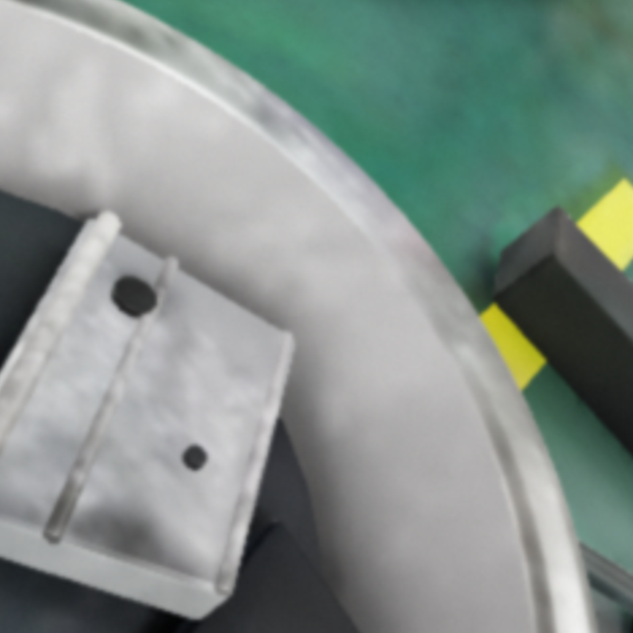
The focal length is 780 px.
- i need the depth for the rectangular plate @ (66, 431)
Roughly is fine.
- Roughly 4 inches from the viewpoint.
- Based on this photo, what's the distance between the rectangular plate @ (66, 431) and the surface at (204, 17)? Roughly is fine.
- approx 7 inches
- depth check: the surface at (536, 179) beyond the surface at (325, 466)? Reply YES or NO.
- YES.
